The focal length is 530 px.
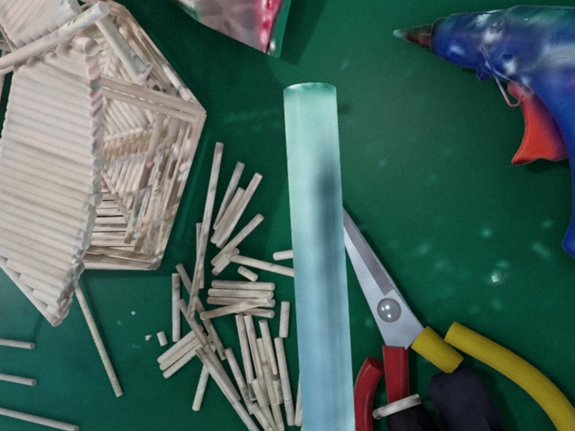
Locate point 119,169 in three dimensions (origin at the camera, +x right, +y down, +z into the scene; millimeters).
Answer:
(-119, -33, 377)

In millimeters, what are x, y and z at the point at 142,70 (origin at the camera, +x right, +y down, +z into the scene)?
(-86, -86, 318)

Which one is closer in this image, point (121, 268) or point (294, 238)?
point (294, 238)

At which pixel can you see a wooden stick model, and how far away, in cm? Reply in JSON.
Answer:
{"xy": [85, 95], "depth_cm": 23.2}

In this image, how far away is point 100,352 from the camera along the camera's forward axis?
1.269ft

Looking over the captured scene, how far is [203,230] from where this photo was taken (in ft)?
1.094

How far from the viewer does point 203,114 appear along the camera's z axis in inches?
13.28

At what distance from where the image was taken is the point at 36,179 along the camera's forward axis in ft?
0.837

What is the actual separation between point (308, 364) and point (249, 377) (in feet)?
0.873

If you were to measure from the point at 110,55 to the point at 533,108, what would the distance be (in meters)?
0.281

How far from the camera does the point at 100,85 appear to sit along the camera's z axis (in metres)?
0.231

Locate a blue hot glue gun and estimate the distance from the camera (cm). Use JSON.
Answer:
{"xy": [548, 64], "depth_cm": 21.9}

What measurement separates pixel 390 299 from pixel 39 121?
192 millimetres

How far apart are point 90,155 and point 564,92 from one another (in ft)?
0.675

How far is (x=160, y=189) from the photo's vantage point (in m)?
0.356

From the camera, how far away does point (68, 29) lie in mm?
218

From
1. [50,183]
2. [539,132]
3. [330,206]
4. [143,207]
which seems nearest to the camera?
[330,206]

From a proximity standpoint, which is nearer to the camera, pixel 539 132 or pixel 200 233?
pixel 539 132

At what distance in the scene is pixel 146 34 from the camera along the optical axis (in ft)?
1.194
